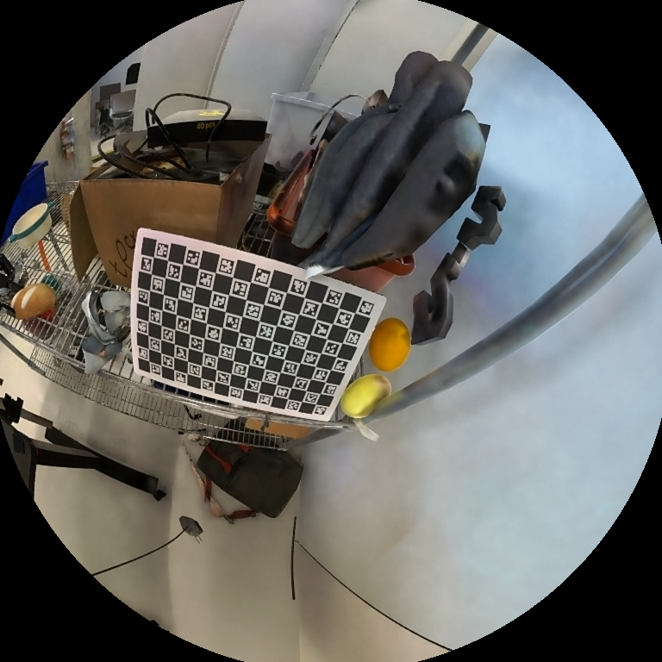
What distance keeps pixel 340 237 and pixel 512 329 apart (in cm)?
15.7

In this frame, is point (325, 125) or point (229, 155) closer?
point (229, 155)

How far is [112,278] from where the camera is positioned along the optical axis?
0.280m

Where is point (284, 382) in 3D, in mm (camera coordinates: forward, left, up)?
(292, 59, -65)

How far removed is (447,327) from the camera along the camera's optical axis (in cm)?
16.1

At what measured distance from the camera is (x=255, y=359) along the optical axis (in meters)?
0.271

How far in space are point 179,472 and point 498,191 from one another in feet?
3.720

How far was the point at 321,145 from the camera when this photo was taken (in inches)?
8.18

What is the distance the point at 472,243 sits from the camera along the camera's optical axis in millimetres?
146

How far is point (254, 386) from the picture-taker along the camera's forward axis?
11.34 inches

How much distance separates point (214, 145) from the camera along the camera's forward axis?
36.7 centimetres

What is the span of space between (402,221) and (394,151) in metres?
0.059

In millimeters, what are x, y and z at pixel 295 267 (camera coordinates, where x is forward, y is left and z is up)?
(234, 37, 65)

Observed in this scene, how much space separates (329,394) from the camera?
0.311 meters

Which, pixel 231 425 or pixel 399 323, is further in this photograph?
pixel 231 425

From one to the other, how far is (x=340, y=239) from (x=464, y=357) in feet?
0.490

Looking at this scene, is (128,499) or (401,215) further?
(128,499)
